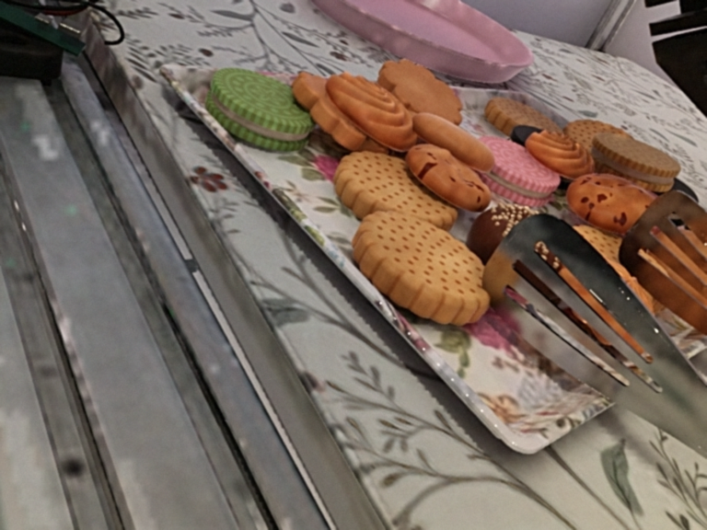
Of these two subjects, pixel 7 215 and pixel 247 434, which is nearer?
pixel 247 434

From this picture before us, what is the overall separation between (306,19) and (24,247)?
1.018 ft

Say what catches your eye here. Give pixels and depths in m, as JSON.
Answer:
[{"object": "brown cookie", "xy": [617, 198], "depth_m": 0.304}, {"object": "yellow round cookie", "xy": [438, 267], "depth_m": 0.218}, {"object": "orange swirl cookie", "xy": [370, 106], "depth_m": 0.271}]

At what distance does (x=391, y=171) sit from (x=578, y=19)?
2.279 feet

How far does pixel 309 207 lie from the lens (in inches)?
9.57

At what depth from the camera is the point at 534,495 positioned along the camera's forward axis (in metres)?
0.174

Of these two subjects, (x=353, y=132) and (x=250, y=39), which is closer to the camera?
(x=353, y=132)

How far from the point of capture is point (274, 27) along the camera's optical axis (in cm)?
40.9

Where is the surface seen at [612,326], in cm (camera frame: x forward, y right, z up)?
(22.8, 8.9, -2.1)

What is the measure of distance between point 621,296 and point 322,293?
8.9cm

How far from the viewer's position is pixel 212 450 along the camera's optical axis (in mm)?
159

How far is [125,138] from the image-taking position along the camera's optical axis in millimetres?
286

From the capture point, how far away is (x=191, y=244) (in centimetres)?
23.5

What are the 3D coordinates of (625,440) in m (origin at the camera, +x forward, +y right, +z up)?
(0.208, 0.085, -0.055)

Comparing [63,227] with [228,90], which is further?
[228,90]

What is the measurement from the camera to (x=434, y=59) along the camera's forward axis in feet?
1.485

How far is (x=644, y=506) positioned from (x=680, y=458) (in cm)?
3.3

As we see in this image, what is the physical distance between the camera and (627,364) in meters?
0.232
